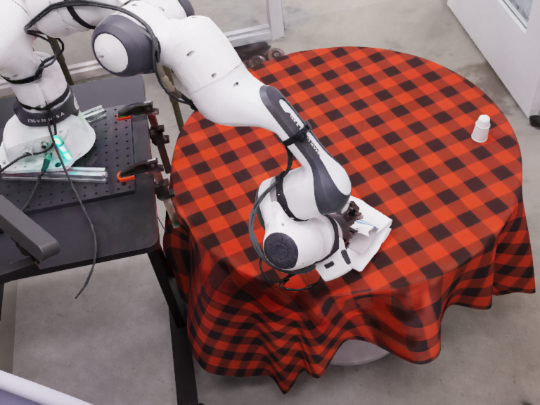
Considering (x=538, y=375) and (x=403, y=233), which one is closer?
(x=403, y=233)

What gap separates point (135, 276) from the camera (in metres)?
2.435

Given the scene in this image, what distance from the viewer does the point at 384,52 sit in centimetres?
198.3

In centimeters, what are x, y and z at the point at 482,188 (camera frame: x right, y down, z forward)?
(52.2, -3.4, 159.3)

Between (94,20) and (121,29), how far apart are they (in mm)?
118

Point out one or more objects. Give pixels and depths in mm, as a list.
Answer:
- small white container (481,133): 1672 mm

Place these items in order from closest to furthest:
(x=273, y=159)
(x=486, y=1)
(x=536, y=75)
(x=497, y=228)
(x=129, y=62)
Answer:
(x=129, y=62) → (x=497, y=228) → (x=273, y=159) → (x=536, y=75) → (x=486, y=1)

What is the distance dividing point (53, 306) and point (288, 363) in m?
1.039

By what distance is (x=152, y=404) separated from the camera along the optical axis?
2.095 m

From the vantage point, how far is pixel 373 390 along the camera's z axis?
2057 mm

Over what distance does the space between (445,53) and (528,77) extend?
530 mm

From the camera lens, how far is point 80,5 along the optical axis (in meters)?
1.101

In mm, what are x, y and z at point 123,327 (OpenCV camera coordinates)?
(-518, 441, 2295)

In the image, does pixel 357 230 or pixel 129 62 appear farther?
pixel 357 230

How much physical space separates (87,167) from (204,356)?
62.3cm

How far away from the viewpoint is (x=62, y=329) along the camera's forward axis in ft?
7.587

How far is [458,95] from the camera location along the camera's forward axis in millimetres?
1825

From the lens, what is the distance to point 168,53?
1.086 metres
